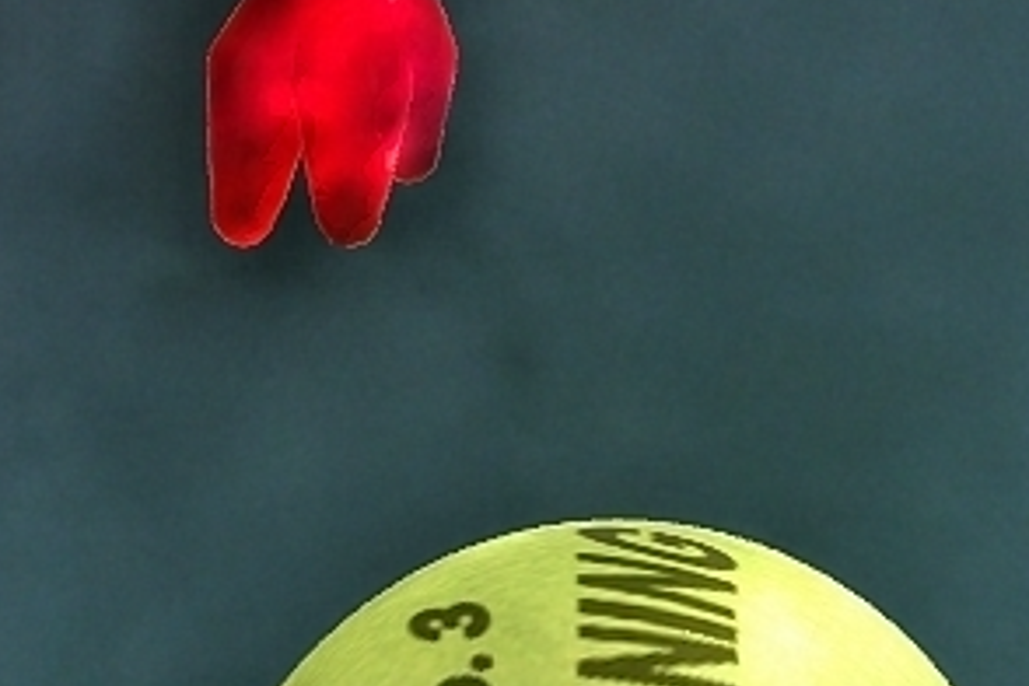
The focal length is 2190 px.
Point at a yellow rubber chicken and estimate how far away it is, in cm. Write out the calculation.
Pixel: (372, 50)
Edge pixels: (227, 21), (448, 21)
Span in pixels = 448 - 227 = 221 px
Real span ≈ 2.0 cm
Depth = focal length · real span / span in pixels = 2190 · 2.0 / 221 = 19.8 cm
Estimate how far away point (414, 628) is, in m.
0.159
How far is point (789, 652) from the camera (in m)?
0.156
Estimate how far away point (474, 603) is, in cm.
15.9
